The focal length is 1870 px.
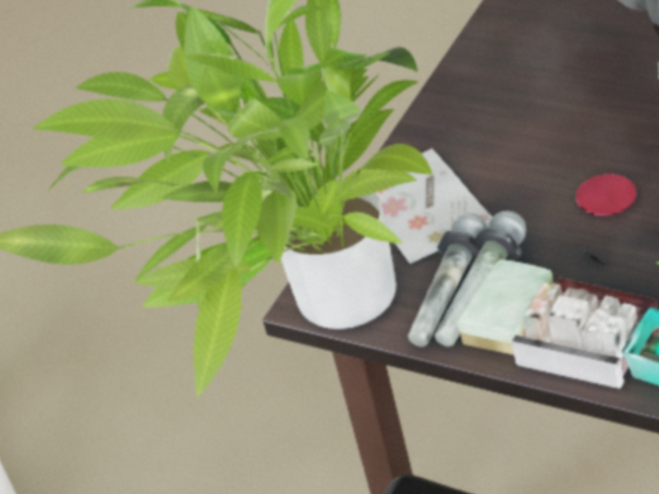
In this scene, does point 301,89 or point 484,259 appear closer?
point 301,89

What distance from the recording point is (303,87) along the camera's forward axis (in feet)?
7.955

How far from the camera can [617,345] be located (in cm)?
248.4

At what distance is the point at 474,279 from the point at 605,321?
0.752 ft

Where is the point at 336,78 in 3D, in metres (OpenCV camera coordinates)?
(0.008, -0.211, 2.331)

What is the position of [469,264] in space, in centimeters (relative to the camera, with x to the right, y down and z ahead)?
(20.4, 2.5, 272.1)

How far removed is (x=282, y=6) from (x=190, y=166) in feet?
1.178

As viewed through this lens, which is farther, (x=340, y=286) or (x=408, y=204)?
(x=408, y=204)

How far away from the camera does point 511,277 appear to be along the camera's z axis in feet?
8.636

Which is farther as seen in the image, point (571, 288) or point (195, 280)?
point (571, 288)

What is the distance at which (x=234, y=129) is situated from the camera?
7.992 ft

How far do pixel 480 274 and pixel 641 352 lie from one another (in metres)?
0.282

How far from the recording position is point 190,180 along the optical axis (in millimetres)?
2601

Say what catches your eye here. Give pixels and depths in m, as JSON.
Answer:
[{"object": "red round coaster", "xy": [596, 195], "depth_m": 2.778}, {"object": "gray cordless microphone", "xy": [492, 237], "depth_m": 2.681}]

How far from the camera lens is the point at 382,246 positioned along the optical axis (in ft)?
8.595

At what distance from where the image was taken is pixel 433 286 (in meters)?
2.654

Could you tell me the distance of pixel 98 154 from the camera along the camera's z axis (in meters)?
2.463

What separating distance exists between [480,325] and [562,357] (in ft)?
0.433
